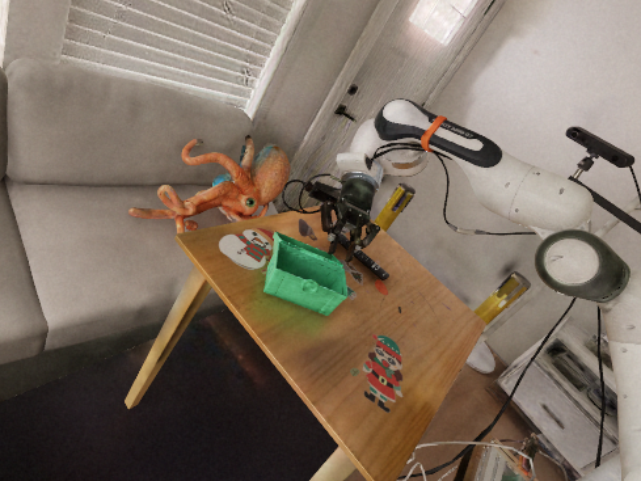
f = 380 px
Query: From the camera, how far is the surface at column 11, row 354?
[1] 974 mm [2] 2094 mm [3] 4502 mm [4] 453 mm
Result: 1
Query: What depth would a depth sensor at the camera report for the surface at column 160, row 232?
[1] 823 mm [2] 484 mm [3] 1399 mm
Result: 3
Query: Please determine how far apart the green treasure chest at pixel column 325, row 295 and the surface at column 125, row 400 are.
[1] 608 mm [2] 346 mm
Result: 1
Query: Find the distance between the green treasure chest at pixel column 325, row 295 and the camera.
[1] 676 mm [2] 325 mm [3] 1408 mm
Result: 1
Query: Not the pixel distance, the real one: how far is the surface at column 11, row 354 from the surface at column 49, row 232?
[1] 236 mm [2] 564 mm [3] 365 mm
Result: 3
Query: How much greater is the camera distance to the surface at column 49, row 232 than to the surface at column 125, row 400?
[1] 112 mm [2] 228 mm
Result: 2
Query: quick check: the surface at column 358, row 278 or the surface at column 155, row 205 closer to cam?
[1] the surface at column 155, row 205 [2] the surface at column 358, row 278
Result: 2
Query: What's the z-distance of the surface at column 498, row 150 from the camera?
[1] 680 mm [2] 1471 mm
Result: 1
